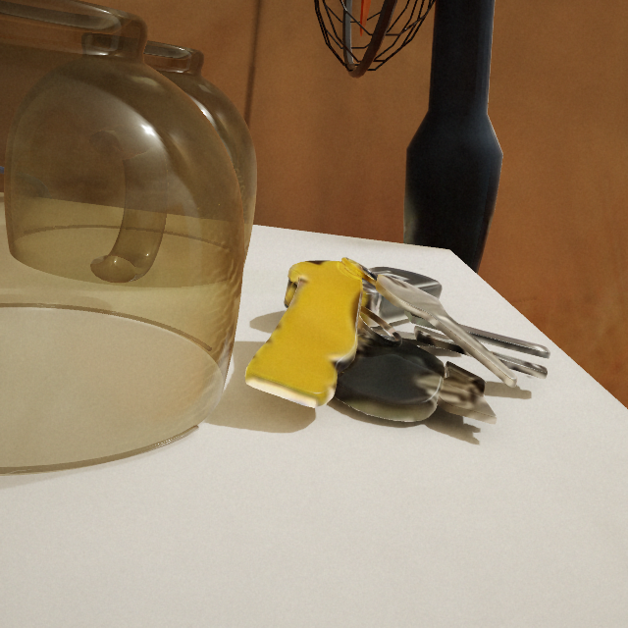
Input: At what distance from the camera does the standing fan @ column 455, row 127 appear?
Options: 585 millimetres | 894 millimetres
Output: 585 millimetres
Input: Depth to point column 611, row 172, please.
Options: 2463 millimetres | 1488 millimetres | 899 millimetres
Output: 899 millimetres
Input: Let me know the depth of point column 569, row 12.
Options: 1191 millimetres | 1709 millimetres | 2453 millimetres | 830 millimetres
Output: 830 millimetres
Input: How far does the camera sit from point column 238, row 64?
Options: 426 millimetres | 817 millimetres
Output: 817 millimetres
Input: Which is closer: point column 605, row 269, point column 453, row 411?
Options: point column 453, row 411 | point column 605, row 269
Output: point column 453, row 411
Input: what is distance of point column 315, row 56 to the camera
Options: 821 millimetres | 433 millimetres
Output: 821 millimetres
